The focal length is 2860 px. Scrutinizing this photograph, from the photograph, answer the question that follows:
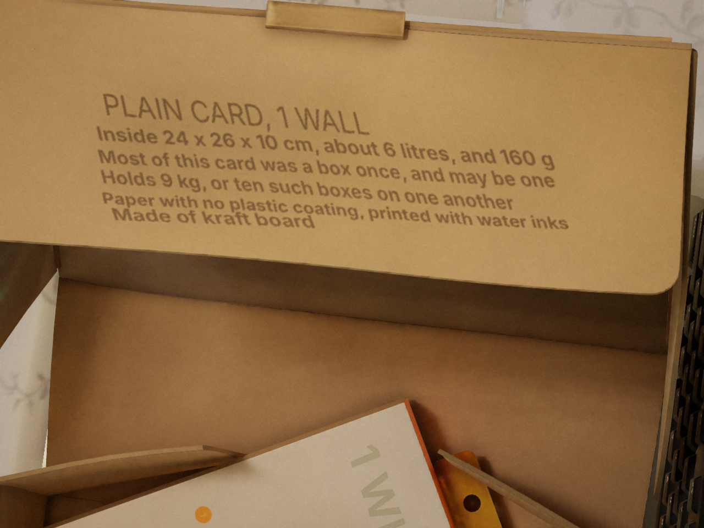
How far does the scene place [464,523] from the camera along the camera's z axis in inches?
50.69

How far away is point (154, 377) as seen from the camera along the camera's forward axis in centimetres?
131.3

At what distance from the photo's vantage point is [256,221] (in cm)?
106.8

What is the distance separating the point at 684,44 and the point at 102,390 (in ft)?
1.21

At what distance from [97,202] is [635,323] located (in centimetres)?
29.1

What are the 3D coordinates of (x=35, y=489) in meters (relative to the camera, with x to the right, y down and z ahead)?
(-0.145, 0.103, 1.308)

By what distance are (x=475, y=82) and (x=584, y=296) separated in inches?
7.51

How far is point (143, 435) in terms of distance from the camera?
1.32 metres

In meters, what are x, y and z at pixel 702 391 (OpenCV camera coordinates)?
(0.146, 0.053, 1.193)

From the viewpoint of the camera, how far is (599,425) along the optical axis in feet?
4.22

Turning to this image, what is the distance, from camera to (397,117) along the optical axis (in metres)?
1.08

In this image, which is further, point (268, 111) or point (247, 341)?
point (247, 341)

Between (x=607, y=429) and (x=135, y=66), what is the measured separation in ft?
1.04

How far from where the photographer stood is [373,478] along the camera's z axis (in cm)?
127.0

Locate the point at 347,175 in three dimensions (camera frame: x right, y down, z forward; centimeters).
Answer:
(-0.2, -3.3, 107.3)

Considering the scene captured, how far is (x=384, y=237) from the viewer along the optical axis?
106.5 centimetres

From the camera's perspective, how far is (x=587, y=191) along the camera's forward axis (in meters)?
1.06

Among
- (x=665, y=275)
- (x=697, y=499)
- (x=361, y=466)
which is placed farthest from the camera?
(x=361, y=466)

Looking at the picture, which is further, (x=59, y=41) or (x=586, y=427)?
(x=586, y=427)

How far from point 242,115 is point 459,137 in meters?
0.08

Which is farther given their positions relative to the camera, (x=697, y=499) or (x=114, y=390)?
(x=114, y=390)

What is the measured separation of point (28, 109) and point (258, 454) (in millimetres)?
252

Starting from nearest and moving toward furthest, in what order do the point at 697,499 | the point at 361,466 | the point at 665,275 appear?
1. the point at 665,275
2. the point at 697,499
3. the point at 361,466
